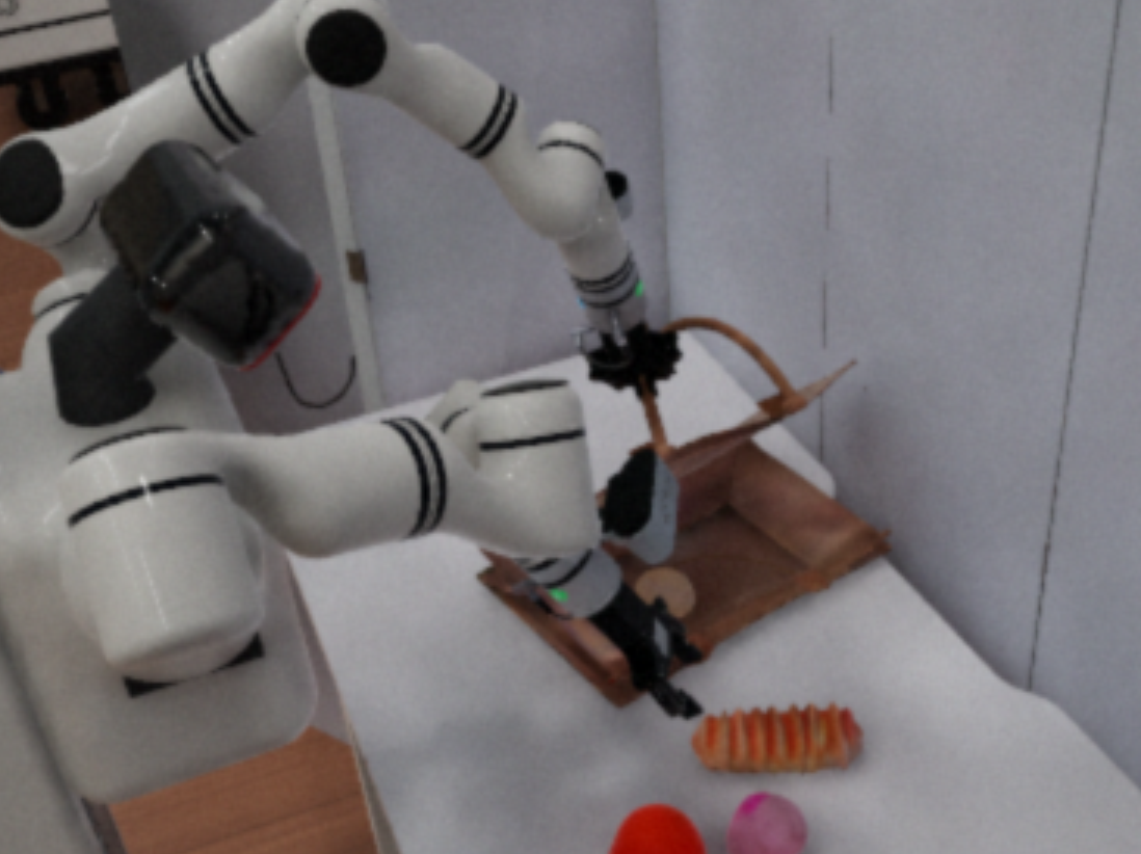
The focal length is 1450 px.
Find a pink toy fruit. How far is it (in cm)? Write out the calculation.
Location: (777, 830)
Edges: (727, 830), (807, 830)
Size in pixels = 807 − 727 = 80 px
Physical size ≈ 6.5 cm
Depth = focal length × physical size / size in pixels = 1450 × 6.5 / 80 = 117.8 cm
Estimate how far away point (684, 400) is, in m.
1.812
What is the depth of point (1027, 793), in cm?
125.0
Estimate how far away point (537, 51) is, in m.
1.708
